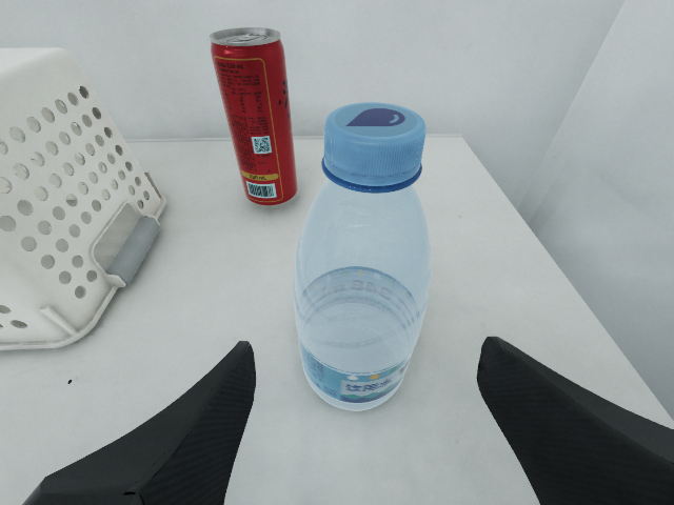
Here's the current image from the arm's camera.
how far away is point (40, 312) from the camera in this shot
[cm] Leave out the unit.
19.7
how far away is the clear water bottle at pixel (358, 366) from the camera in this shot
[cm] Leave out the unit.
13.6
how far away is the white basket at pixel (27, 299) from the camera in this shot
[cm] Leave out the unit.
18.9
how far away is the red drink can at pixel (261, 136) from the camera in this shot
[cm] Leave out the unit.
26.6
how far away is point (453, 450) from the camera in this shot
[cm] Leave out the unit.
17.2
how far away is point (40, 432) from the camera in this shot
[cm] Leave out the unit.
17.7
